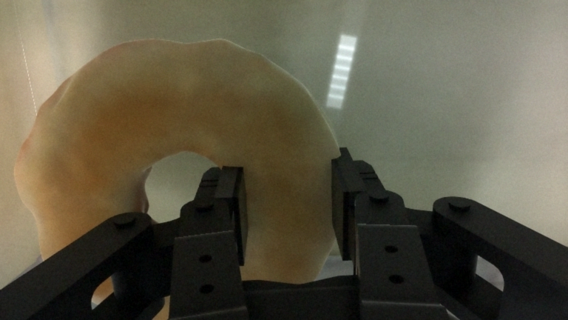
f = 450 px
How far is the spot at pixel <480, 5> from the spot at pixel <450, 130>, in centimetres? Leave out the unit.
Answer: 6.5
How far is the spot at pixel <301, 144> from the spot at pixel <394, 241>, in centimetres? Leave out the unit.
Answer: 5.8
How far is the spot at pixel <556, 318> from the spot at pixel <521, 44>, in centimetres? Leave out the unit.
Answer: 18.6
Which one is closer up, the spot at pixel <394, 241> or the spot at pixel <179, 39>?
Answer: spot at pixel <394, 241>
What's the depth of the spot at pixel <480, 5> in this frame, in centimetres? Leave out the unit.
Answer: 22.5
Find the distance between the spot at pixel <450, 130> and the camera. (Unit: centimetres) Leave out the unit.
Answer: 24.4
